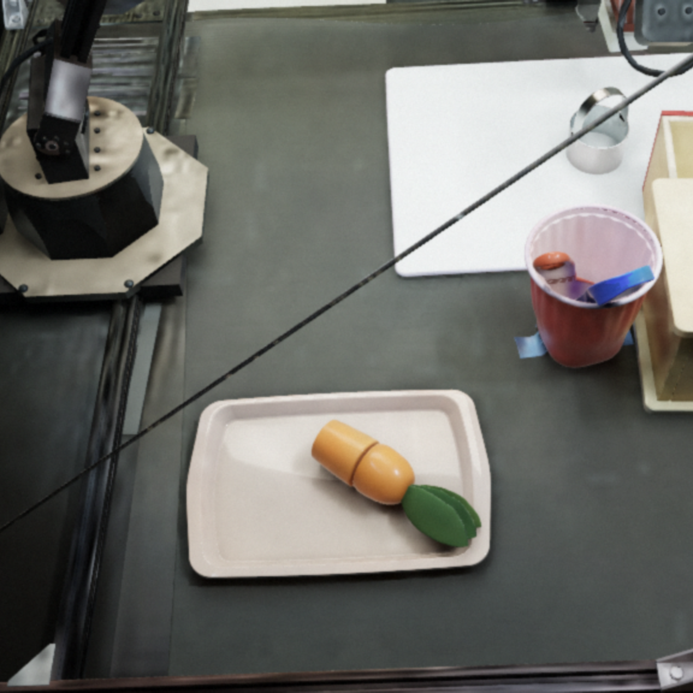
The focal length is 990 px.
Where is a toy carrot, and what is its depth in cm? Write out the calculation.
Pixel: (439, 504)
Opposite edges: (361, 460), (475, 536)
Size in pixels = sqrt((475 - 361)**2 + (536 - 460)**2) = 137 px
Physical size ~ 9.8 cm
Distance = focal length * physical size / size in pixels = 990 * 9.8 / 137 = 70.8 cm
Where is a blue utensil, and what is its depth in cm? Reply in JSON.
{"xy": [598, 292], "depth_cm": 68.6}
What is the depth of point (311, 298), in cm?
86.6
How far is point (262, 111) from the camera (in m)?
1.01
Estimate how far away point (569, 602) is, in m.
0.70
